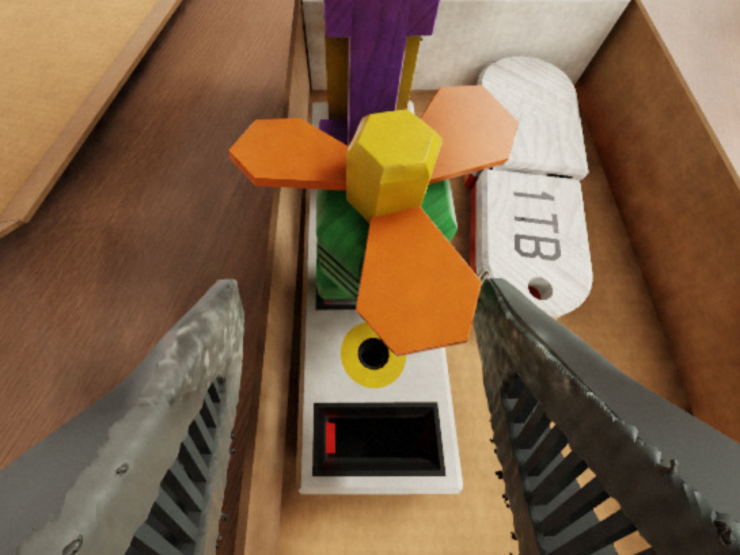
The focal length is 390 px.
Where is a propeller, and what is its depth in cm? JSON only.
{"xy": [420, 289], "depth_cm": 7.9}
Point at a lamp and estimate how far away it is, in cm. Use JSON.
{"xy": [367, 79], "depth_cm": 11.9}
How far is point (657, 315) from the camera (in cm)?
17.5
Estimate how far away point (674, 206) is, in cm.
16.8
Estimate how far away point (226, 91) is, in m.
0.251
